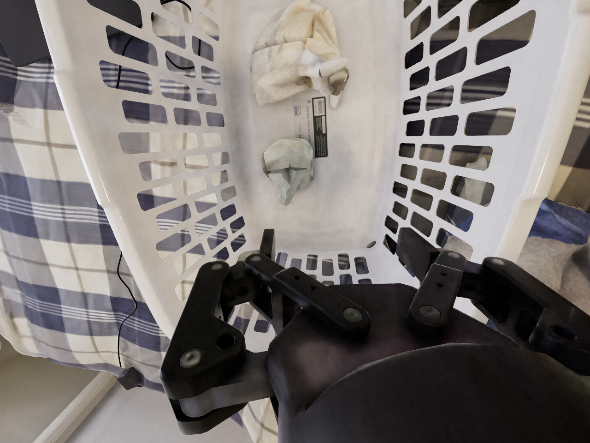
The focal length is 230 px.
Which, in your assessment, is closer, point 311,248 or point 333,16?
point 333,16

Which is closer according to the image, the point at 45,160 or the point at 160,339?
the point at 45,160

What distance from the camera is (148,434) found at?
1.089 m

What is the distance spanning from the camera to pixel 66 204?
551 mm

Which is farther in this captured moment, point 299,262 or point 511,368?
point 299,262

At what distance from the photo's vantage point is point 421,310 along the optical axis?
0.256 ft

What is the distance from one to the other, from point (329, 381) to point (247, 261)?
0.065m

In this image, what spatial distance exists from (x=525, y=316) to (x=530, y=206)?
0.496ft

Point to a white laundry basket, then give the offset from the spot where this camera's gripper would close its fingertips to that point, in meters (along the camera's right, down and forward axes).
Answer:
[550, 74], offset (0.157, -0.116, -0.008)

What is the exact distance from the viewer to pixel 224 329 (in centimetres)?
7.6

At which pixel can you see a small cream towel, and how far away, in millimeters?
(322, 71), 276 millimeters

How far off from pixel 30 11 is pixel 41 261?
56.8cm

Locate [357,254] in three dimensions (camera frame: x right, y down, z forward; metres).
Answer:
(0.127, 0.067, 0.471)

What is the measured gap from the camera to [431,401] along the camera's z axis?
0.036m

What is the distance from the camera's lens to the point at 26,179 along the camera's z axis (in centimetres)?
53.7

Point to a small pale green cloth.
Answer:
[292,166]

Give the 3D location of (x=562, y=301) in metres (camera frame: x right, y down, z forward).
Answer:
(0.101, 0.030, 0.087)

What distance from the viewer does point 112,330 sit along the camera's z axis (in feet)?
2.281

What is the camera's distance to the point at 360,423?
38 mm

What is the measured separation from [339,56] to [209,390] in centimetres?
39.2

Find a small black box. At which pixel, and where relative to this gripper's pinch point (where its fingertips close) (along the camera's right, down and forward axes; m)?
(131,374), offset (-0.560, 0.485, 0.572)
